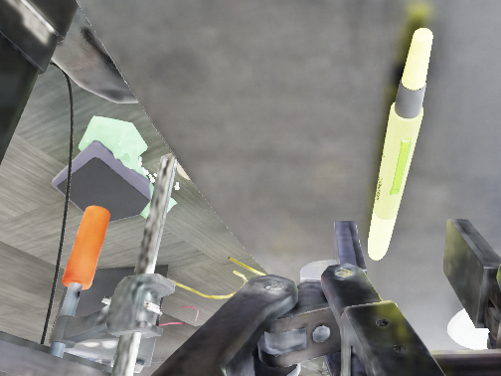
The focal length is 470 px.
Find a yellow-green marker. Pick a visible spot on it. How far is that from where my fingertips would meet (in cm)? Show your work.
Where the fingertips would meet: pixel (398, 243), depth ≈ 17.2 cm
Yellow-green marker: pixel (406, 134), depth ≈ 18.3 cm
Forward = object depth - fingertip depth = 18.3 - 17.2 = 1.1 cm
Right of the fingertips ≈ 0.5 cm
Down from the fingertips ≈ -4.2 cm
Total distance = sqrt(forward^2 + right^2 + down^2) = sqrt(1.1^2 + 0.5^2 + (-4.2)^2) = 4.4 cm
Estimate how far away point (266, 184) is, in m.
0.234
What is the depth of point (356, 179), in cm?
23.1
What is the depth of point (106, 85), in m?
0.988
